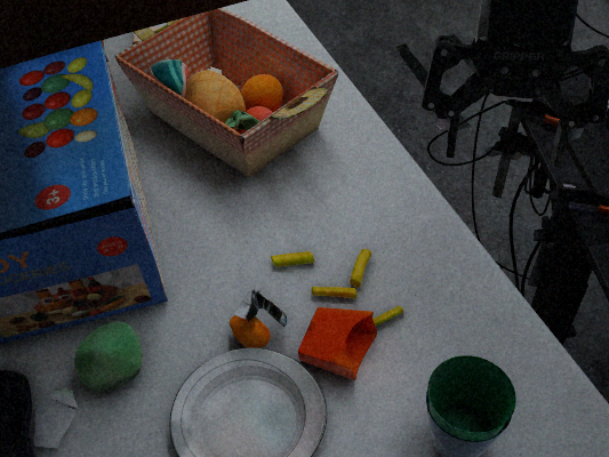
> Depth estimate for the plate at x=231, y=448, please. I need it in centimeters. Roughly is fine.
72
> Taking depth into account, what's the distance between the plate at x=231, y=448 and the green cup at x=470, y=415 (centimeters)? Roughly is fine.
24
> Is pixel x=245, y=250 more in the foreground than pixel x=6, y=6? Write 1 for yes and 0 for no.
0
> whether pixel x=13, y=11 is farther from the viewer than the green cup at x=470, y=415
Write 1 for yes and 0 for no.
0
